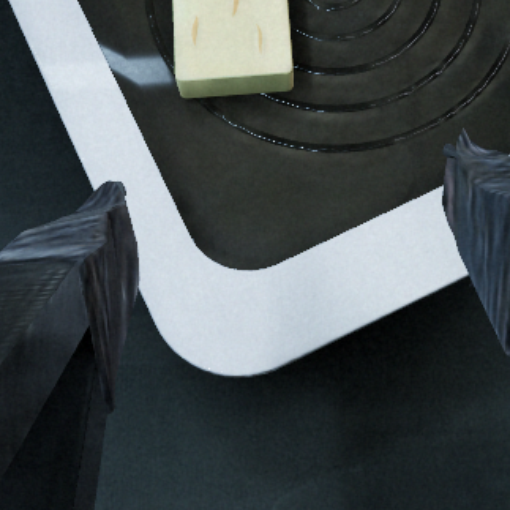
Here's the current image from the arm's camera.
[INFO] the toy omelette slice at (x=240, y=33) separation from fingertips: 7.7 centimetres.
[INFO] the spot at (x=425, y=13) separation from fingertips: 9.7 centimetres.
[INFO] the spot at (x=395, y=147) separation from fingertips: 7.5 centimetres.
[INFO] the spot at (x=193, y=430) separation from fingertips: 10.4 centimetres.
